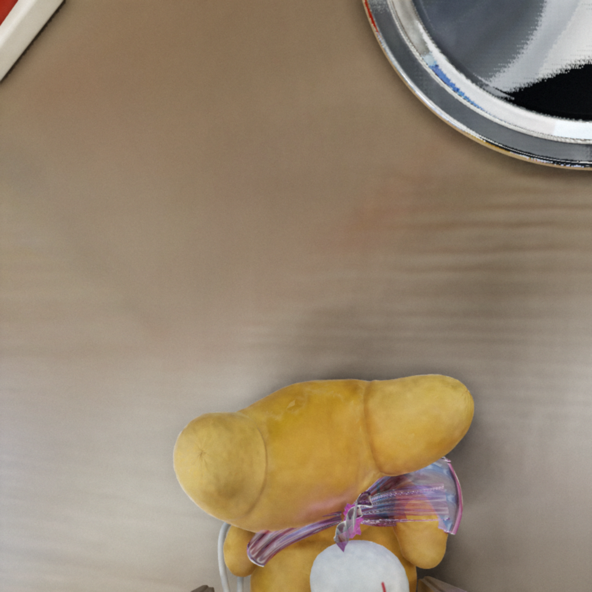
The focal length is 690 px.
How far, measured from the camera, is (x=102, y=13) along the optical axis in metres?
0.162

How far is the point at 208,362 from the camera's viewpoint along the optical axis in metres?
0.165

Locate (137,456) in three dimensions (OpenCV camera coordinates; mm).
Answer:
(-40, 40, 174)

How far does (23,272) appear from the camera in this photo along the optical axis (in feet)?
0.584

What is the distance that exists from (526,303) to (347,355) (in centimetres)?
4.0

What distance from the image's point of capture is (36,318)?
179mm

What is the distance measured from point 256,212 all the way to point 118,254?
0.037 meters

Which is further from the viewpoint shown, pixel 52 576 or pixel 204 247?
pixel 52 576

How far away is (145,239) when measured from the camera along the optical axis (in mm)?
166

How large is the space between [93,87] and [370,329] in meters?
0.088

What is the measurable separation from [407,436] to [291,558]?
3.5 cm

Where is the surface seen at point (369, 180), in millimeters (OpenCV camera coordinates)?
(16, -25, 148)

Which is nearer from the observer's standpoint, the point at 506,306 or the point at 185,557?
the point at 506,306

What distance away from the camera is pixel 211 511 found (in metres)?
0.127

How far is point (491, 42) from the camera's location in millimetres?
135

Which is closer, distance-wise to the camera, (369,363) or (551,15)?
(551,15)

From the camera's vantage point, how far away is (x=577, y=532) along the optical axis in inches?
5.64
